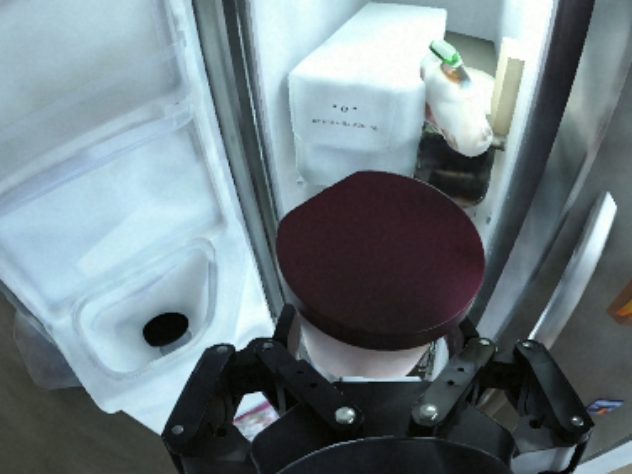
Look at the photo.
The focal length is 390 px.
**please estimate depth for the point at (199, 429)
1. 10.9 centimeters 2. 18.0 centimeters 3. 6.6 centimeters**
1. 10.9 centimeters

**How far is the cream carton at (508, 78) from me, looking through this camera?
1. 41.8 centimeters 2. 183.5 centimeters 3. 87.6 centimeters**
1. 41.8 centimeters

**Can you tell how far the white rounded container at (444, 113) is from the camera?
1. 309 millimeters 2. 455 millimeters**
2. 455 millimeters

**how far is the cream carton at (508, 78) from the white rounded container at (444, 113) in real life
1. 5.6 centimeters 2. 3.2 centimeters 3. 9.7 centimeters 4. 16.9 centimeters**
3. 9.7 centimeters

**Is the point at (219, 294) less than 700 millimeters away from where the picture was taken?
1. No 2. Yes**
2. Yes

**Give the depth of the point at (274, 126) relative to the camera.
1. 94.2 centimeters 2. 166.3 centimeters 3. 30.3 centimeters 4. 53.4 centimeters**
4. 53.4 centimeters

